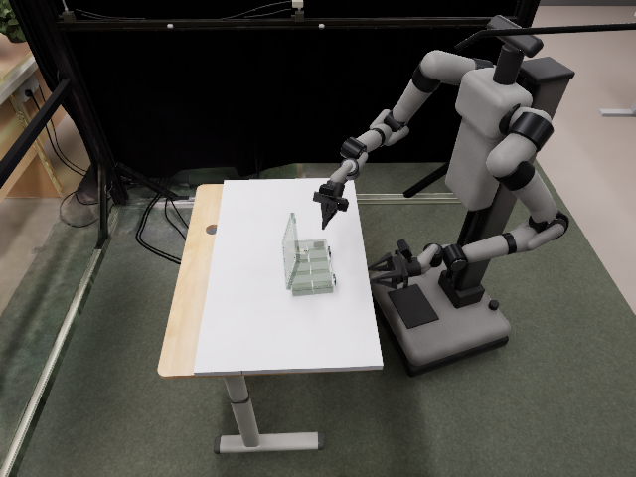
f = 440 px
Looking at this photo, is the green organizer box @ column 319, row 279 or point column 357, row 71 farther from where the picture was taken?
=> point column 357, row 71
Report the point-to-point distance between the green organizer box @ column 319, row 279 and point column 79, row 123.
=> 5.8 feet
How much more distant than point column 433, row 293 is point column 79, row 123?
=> 1.3 feet
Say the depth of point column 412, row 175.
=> 9.4 feet
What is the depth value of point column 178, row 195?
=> 8.8 feet
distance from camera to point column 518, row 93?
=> 3.8 feet
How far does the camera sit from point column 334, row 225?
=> 5.0 feet
